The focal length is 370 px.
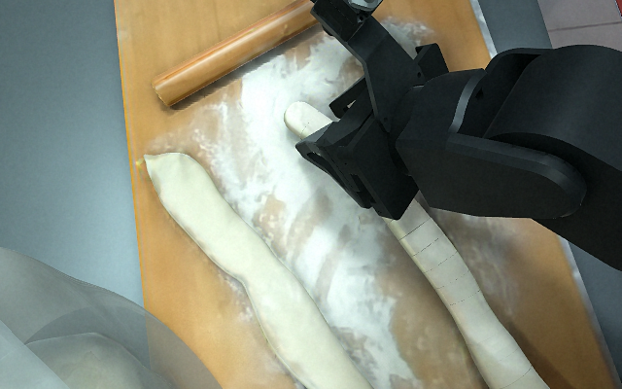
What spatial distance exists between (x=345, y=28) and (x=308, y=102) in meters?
0.14

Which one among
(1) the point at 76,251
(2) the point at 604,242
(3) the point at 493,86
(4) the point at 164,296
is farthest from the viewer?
(1) the point at 76,251

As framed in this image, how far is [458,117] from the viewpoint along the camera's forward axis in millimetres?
179

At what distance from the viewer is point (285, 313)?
10.36 inches

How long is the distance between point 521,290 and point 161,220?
11.55 inches

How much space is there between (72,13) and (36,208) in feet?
0.66

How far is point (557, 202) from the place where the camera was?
0.513 feet

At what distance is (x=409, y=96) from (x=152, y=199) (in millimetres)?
219

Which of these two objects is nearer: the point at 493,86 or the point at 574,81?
the point at 574,81

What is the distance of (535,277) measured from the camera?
0.29 meters

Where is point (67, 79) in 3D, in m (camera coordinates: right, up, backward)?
(-0.235, 0.111, -0.358)

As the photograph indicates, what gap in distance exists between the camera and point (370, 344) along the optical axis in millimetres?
282

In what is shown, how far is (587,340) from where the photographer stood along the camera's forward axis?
0.28 m

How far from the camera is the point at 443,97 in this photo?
187 millimetres

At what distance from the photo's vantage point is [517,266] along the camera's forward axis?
29.6 cm

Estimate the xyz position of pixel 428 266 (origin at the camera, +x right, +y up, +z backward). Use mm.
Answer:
(88, -54, -278)

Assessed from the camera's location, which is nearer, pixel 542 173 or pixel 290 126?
pixel 542 173
